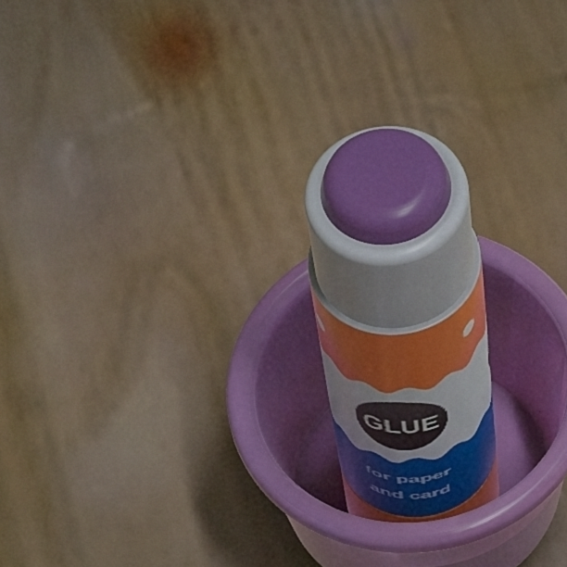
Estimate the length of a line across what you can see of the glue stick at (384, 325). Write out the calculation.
True size ≈ 2.7 cm
Opposite edges: (318, 334), (485, 313)
Apparent size = √((485 − 318)² + (334 − 313)²) = 168 px
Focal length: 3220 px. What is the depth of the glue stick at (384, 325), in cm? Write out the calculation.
Distance from the camera = focal length × true size / apparent size = 3220 × 2.7 / 168 = 51.8 cm
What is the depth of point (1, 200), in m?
0.62
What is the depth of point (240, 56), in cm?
63.2
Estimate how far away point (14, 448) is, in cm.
59.1
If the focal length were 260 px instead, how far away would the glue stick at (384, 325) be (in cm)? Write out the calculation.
Distance from the camera = focal length × true size / apparent size = 260 × 2.7 / 168 = 4.2 cm
